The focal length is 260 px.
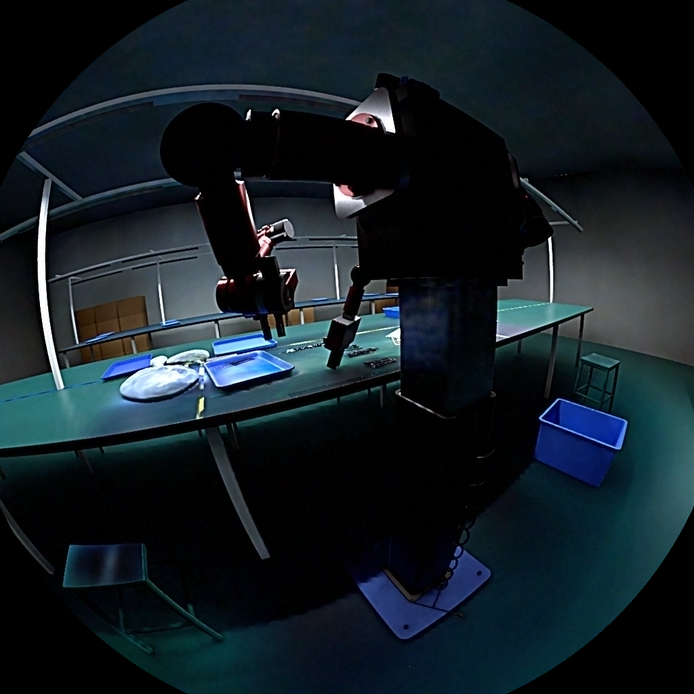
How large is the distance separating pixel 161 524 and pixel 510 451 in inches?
79.90

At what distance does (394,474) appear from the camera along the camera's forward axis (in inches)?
23.21

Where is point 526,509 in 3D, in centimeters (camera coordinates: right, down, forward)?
(85.3, 77.6, 87.7)

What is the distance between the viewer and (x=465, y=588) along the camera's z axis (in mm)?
576

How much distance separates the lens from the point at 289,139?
24.1cm

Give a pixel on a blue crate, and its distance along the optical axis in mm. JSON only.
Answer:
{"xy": [567, 423], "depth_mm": 1247}

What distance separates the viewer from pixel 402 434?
1.758ft

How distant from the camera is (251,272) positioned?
0.432m

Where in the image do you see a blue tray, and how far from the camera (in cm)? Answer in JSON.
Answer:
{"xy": [221, 377], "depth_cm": 79.2}

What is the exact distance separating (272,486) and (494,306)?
1377 mm

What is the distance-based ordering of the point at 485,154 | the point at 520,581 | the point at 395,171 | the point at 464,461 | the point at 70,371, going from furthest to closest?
the point at 70,371 → the point at 520,581 → the point at 464,461 → the point at 485,154 → the point at 395,171

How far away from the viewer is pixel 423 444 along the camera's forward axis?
1.559ft

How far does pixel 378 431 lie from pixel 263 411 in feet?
4.417

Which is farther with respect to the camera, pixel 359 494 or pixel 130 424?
pixel 359 494

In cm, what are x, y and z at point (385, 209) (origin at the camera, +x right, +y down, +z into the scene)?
(6.0, -21.5, 37.0)

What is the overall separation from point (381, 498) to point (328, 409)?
3.594 feet

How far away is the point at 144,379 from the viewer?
2.323 ft

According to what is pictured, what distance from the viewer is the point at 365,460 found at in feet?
4.852

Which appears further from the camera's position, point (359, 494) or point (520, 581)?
point (359, 494)
